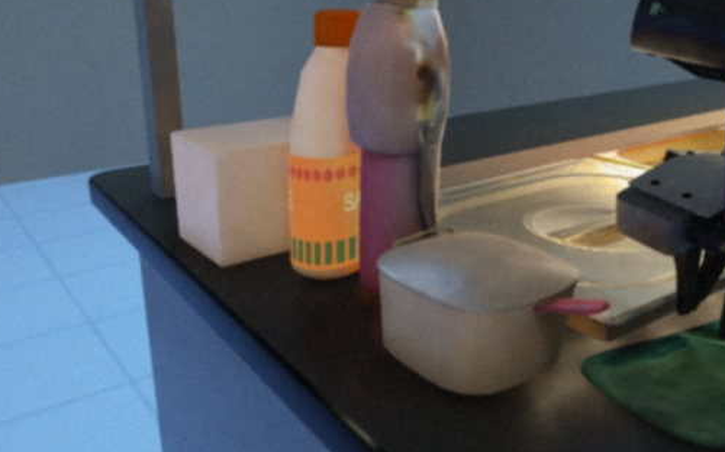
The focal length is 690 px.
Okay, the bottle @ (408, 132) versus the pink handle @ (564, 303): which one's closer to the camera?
the pink handle
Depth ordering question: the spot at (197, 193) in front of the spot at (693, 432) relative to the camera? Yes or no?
no
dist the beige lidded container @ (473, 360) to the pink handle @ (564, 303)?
approximately 5.9 centimeters
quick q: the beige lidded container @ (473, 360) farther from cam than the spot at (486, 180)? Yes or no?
no
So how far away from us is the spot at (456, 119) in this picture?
approximately 116.5 centimeters
